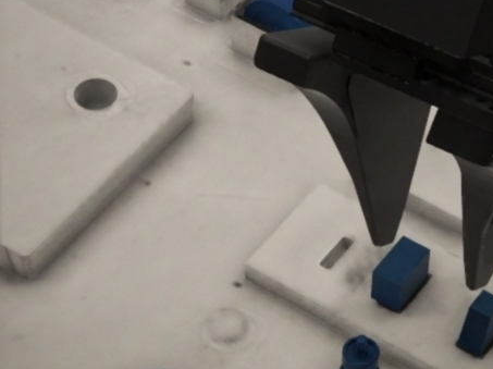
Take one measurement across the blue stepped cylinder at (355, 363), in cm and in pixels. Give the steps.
Actual size ≈ 1.3 cm
Endpoints: (341, 363), (378, 363)
Size in pixels = 378 − 341 = 37 px
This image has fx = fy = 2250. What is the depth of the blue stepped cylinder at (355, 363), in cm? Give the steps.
Distance from the camera = focal length × actual size ÷ size in pixels = 2250 × 1.3 ÷ 37 = 79.1 cm
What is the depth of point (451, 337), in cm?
82.6
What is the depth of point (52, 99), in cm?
88.9
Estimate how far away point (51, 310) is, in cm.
83.4
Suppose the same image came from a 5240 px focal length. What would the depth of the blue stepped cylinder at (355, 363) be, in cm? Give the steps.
Distance from the camera = focal length × actual size ÷ size in pixels = 5240 × 1.3 ÷ 37 = 184.1 cm
